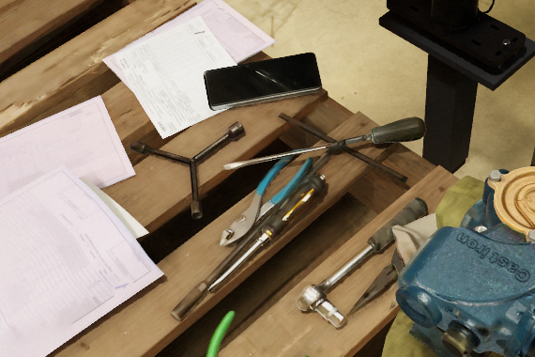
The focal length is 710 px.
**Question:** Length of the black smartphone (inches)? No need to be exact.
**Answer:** 6

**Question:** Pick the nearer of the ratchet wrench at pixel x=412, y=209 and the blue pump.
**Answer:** blue pump

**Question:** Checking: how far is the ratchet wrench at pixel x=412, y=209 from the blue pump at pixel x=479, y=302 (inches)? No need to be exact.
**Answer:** 11

